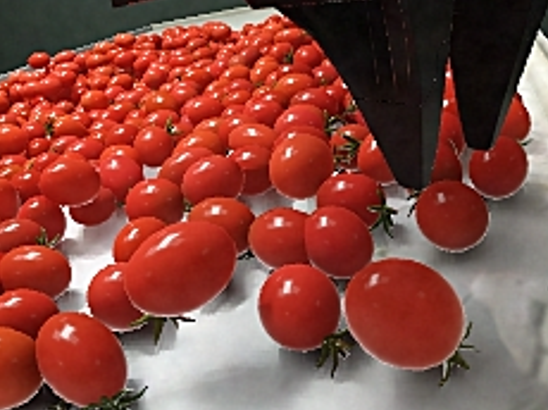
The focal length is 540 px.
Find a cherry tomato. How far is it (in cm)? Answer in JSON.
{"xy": [453, 225], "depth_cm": 17.4}
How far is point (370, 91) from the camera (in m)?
0.16
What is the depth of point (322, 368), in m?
0.14
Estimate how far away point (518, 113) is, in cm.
25.4
